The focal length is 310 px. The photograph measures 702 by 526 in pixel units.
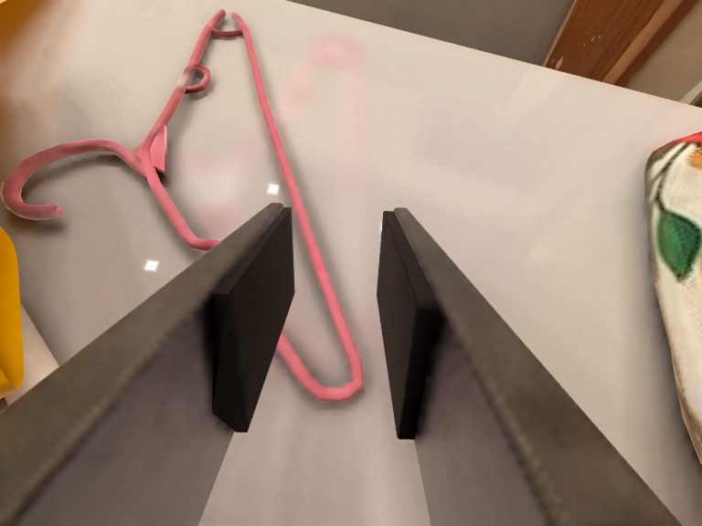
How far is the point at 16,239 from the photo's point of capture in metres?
0.144

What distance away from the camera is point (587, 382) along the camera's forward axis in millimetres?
123

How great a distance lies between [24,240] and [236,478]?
0.145 m

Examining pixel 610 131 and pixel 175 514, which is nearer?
pixel 175 514

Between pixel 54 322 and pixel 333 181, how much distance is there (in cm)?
13.6

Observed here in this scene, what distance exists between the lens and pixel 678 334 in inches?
4.63

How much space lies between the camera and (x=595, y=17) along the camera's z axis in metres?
1.290

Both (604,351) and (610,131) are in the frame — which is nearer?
(604,351)

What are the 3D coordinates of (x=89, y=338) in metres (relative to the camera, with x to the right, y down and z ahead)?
(-0.105, 0.030, 0.125)

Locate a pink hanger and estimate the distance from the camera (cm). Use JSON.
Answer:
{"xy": [150, 158], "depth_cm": 15.7}

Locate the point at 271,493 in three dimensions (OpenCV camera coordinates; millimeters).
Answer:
(-26, 77, 104)

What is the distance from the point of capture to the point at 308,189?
162 mm

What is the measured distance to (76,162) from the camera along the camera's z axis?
6.54 inches

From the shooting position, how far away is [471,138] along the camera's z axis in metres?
0.183

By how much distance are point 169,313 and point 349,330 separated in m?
0.098

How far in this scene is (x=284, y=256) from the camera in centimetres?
8.2

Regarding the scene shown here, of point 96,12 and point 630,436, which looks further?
point 96,12

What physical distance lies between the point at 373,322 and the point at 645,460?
10.8cm
